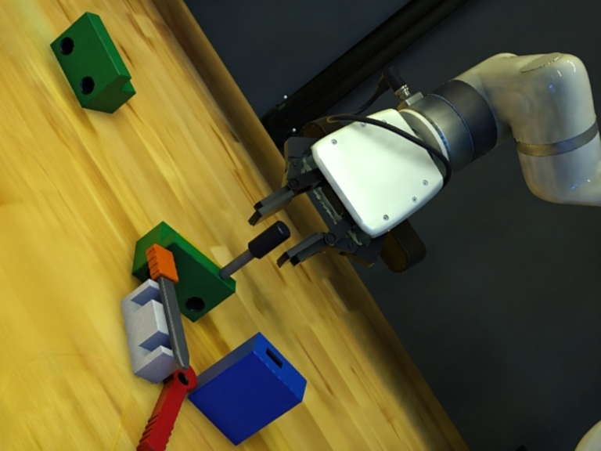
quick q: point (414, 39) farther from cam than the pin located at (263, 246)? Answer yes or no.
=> Yes.
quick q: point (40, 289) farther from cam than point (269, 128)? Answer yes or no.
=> No.
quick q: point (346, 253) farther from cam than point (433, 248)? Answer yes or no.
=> No.
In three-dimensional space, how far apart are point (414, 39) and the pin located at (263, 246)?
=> They're about 57.4 cm apart.
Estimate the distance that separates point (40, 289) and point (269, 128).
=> Looks like 71.2 cm.
